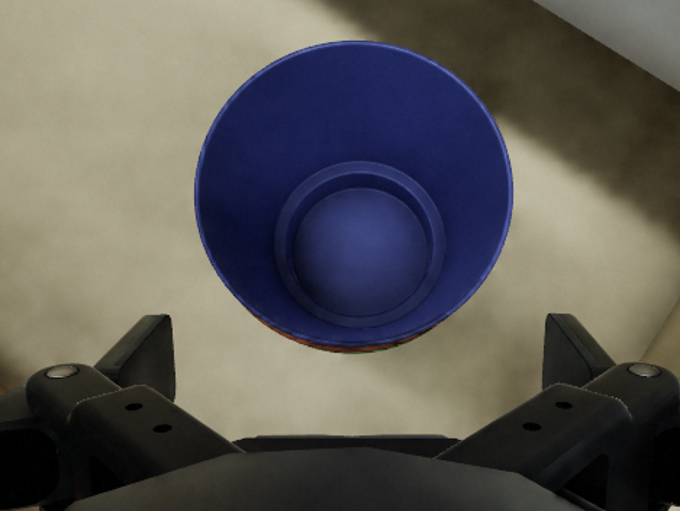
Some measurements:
Input: Which would the camera see as farther away: the blue cup located at 322,142 or pixel 571,138?
Output: Pixel 571,138
Input: Compute the depth of pixel 674,411 in camera coordinates.
Output: Approximately 12.2 cm
Input: In terms of distance from the camera, does pixel 615,6 exceed pixel 653,307?
Output: No
Input: How much is the distance from pixel 653,307 to the blue cup located at 322,142?
Output: Approximately 14.6 cm
Input: What's the range from the camera to pixel 553,41?
Output: Approximately 30.7 cm
Input: closest to cam between pixel 380,19 and pixel 418,134?
Output: Pixel 418,134
